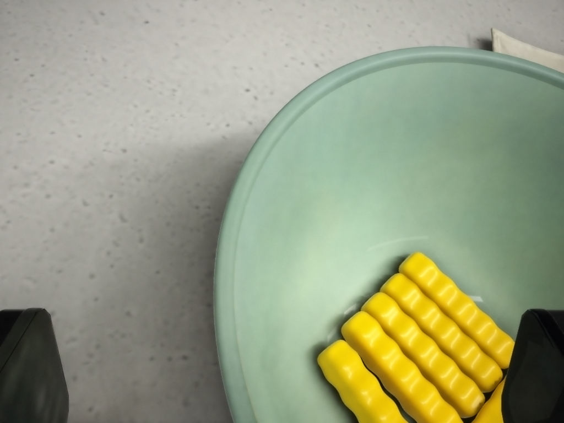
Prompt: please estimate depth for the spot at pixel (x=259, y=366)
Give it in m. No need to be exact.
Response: The camera depth at the spot at pixel (x=259, y=366) is 0.16 metres.

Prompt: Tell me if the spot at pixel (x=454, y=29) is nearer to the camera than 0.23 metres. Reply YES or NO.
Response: NO.

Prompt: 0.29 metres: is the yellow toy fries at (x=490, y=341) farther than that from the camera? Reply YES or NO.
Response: NO.

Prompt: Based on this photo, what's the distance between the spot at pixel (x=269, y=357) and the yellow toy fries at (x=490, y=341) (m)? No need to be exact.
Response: Going straight from the spot at pixel (x=269, y=357) to the yellow toy fries at (x=490, y=341) covers 0.09 metres.

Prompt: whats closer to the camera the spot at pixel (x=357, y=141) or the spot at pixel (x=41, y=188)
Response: From the camera's viewpoint, the closer of the spot at pixel (x=357, y=141) and the spot at pixel (x=41, y=188) is the spot at pixel (x=357, y=141).

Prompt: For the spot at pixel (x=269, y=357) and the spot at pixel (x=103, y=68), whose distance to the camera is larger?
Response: Seen from the camera, of the spot at pixel (x=269, y=357) and the spot at pixel (x=103, y=68) the further one is the spot at pixel (x=103, y=68).

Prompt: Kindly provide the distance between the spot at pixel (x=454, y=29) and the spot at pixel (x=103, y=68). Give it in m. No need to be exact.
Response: The segment joining the spot at pixel (x=454, y=29) and the spot at pixel (x=103, y=68) has a length of 0.20 metres.

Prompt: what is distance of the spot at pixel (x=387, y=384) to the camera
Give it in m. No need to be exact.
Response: Relative to the camera, the spot at pixel (x=387, y=384) sits at a depth of 0.19 metres.

